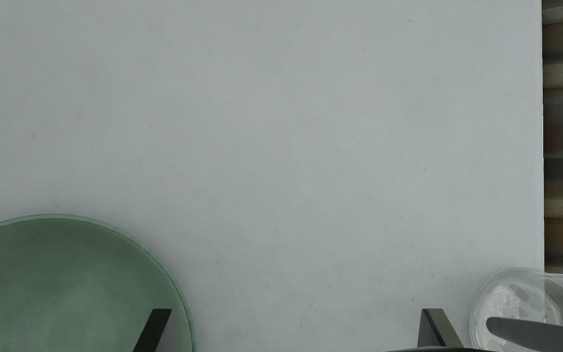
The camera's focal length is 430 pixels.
Prompt: What lateral offset do the fingertips have to make up to be aligned with pixel (497, 73)? Round it.
Response: right 7 in

Prompt: Looking down from my wrist, is pixel (20, 221) off to my left? (Y/N)
Response: Y

Prompt: What is the forward (approach-axis) distance from the jaw tips to pixel (20, 221)? Round it.
Response: 2 in

